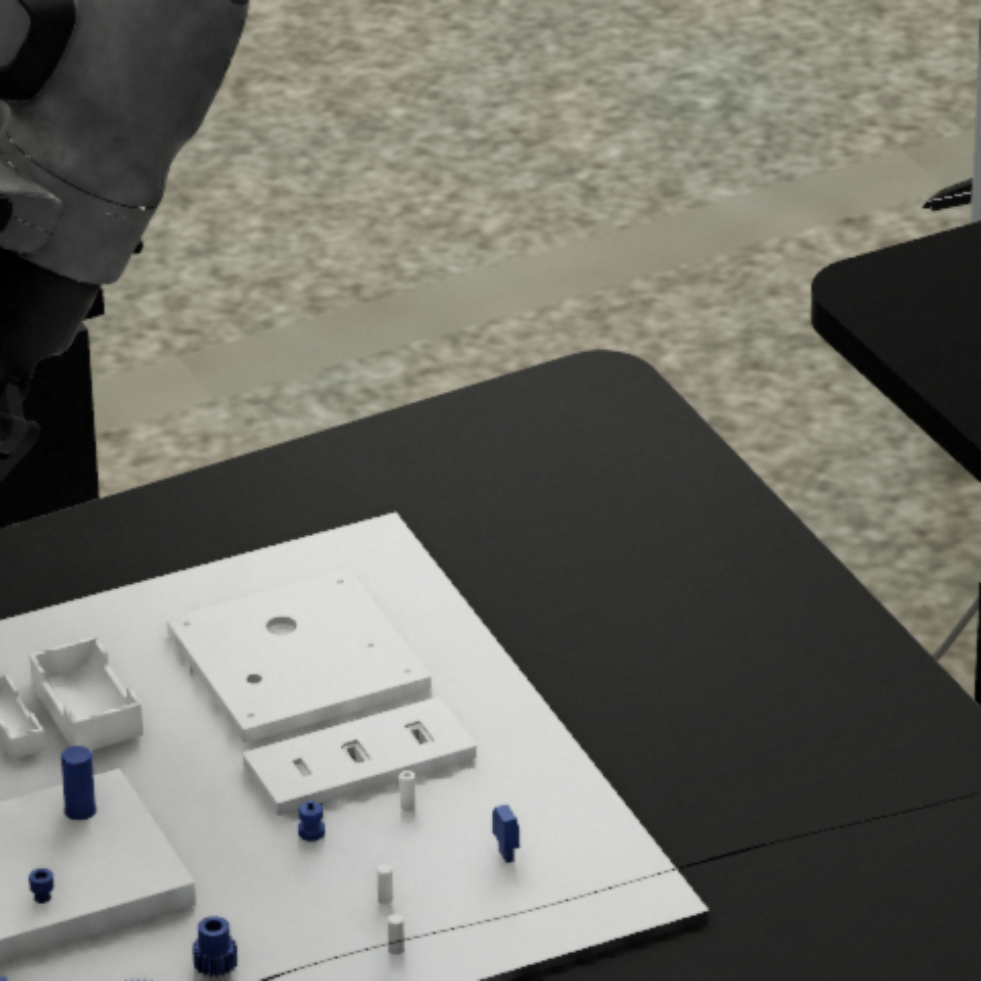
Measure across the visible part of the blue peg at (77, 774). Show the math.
Actual size ≈ 3.9 cm
Edge pixels: (75, 746), (81, 819)
Apparent size = sqrt((81 - 75)^2 + (819 - 746)^2) = 73 px
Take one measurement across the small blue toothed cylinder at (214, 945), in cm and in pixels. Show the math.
Actual size ≈ 2.9 cm
Edge pixels: (214, 915), (214, 974)
Apparent size = 974 - 915 = 59 px
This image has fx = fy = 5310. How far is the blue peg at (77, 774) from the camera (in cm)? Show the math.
Depth = focal length * actual size / apparent size = 5310 * 3.9 / 73 = 283.7 cm
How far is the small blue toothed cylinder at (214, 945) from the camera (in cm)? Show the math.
Depth = focal length * actual size / apparent size = 5310 * 2.9 / 59 = 261.0 cm
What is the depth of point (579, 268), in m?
4.539
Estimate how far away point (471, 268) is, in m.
4.547
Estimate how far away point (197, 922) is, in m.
2.659
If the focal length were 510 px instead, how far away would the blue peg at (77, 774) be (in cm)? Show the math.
Depth = focal length * actual size / apparent size = 510 * 3.9 / 73 = 27.2 cm
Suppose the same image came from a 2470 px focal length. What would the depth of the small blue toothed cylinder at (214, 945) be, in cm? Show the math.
Depth = focal length * actual size / apparent size = 2470 * 2.9 / 59 = 121.4 cm
